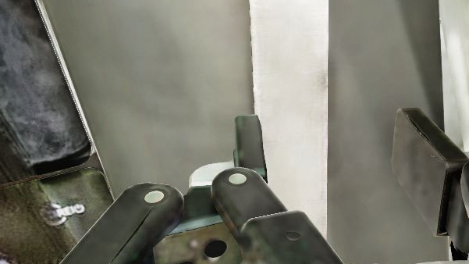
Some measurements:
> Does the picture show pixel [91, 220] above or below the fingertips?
below
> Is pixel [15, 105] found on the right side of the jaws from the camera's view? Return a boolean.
false
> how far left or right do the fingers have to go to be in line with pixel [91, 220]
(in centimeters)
left by 8.5 cm
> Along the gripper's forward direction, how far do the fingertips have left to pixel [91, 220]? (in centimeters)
about 3.5 cm
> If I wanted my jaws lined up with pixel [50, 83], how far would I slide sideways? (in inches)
left by 3.7 in
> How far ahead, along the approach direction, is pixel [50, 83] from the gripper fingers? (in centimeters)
about 3.2 cm
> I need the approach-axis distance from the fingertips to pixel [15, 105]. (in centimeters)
about 3.1 cm
